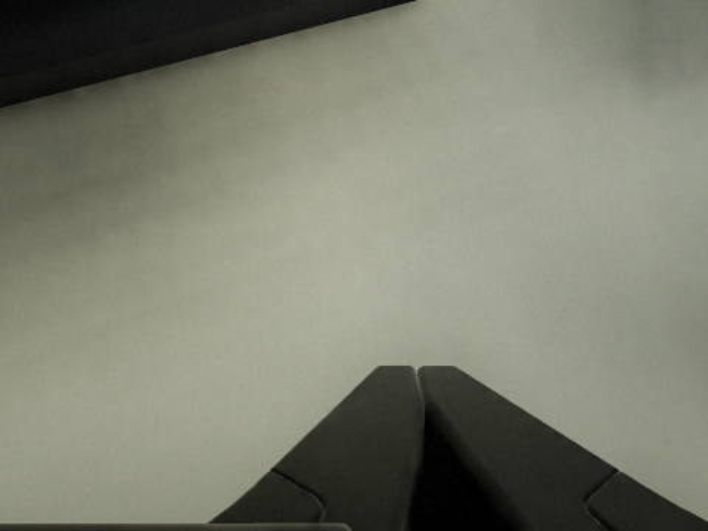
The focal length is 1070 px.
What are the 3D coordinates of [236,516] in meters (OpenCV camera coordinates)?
(-0.008, 0.017, 0.071)

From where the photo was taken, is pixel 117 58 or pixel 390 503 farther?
pixel 117 58

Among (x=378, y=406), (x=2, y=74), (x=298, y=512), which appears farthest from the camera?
(x=2, y=74)

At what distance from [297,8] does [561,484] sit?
118mm

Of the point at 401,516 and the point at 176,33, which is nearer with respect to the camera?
the point at 401,516

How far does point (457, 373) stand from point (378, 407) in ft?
0.05

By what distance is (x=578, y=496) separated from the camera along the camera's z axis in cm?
7.5

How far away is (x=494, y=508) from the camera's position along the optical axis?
3.01 inches

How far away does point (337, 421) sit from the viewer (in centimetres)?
9.2

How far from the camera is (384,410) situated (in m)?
0.10

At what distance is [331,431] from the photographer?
90mm

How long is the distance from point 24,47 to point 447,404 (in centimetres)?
10.6

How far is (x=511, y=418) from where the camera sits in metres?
0.09

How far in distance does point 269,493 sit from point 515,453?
0.068ft

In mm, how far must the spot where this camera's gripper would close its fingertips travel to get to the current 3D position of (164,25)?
88

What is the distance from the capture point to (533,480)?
7.8cm

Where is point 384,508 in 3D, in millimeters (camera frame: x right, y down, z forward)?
(2, 17, 73)

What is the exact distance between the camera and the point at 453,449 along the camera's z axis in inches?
3.49

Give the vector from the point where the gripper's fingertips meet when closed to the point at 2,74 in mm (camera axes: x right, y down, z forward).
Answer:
(-61, -46, 51)

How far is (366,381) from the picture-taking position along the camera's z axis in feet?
0.34

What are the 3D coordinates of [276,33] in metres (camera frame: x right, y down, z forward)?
(-0.013, -0.039, 0.180)

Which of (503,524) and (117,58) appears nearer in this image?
(503,524)

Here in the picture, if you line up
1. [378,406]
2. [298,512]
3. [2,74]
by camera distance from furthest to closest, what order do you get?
[2,74]
[378,406]
[298,512]

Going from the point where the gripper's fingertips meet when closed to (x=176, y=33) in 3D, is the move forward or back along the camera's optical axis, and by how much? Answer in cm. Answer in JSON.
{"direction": "forward", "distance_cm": 5.7}

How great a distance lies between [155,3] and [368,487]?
12.0 centimetres
